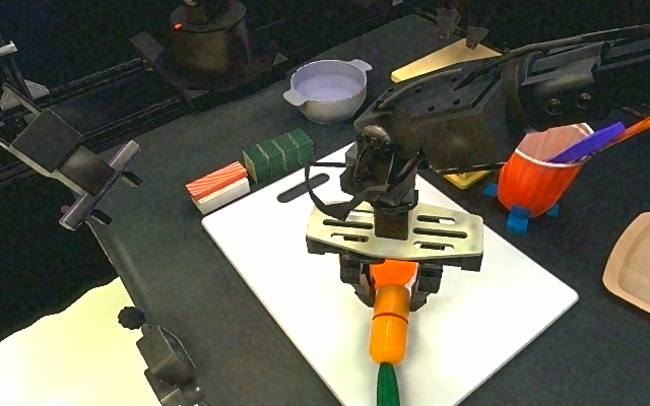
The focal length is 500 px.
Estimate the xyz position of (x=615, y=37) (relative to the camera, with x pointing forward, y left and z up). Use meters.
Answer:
(0.226, -0.132, 0.075)

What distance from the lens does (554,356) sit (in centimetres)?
49.4

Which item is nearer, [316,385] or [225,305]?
[316,385]

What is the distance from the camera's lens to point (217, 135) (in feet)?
2.514

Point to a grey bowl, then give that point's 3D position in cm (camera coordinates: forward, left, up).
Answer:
(317, 91), at (82.6, 1.3, 18.4)

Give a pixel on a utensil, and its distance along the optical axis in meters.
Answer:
[578, 152], 0.512 meters

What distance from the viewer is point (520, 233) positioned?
0.605 metres

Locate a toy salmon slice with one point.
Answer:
[222, 180]

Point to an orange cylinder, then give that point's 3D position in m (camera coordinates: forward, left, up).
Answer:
(383,347), at (0.460, -0.054, -0.133)

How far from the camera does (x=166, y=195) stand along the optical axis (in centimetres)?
67.8

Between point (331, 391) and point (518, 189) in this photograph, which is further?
point (518, 189)

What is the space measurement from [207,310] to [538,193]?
396 millimetres

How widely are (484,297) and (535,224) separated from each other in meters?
0.138

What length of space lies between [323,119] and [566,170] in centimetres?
35.3

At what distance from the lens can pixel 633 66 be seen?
215mm

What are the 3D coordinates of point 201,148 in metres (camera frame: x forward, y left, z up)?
(0.745, 0.184, 0.081)

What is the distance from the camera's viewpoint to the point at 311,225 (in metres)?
0.441

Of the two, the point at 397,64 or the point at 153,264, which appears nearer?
the point at 153,264

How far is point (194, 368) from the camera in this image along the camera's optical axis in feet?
1.588

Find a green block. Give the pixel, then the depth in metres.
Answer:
(250,156), 0.671 metres

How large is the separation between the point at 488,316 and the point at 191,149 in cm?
47.4

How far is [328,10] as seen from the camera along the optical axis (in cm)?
105.5
